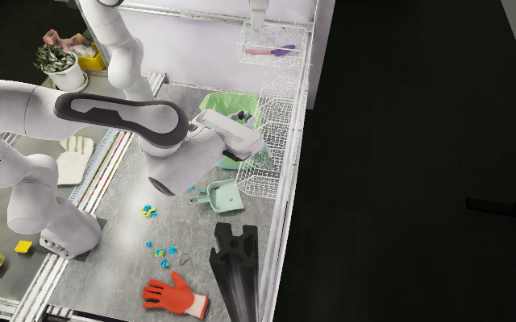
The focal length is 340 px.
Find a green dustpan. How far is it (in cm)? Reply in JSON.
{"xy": [227, 191], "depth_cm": 139.5}
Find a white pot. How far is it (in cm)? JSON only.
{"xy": [61, 73], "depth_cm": 162.0}
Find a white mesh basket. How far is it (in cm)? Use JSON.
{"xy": [270, 27], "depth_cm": 142.7}
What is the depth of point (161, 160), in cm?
77.2
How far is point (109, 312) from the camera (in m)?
1.136
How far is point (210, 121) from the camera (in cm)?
87.8
